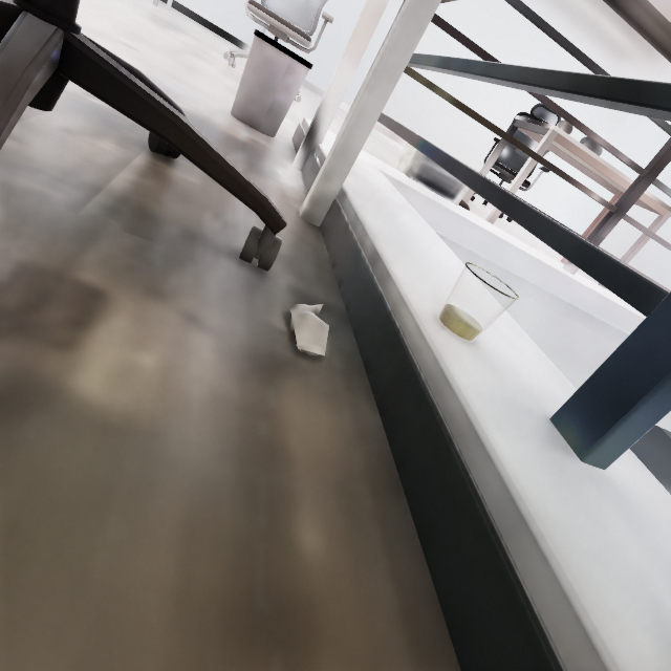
Prompt: How distant is the clear cup at column 483, row 304 from the crumpled white tissue at column 306, row 325 in mm?
Response: 213 mm.

Prompt: What distance separates the office chair at column 48, row 34 from the camera in mm?
Response: 476 mm.

Prompt: Guess how far the clear cup at column 483, row 304 is from the lens. I need it in mm.
Response: 528 mm.

Prompt: Based on this photo, what's the distance between the office chair at column 48, row 34 and the waste bin at column 288, row 71 in mm?
Response: 1236 mm.

Prompt: At what distance from the camera does the waste bin at column 288, row 71 appear in mm?
Response: 1555 mm.

Prompt: Need depth of the crumpled white tissue at column 306, row 325 from the camera. I need it in mm.
Response: 564 mm.

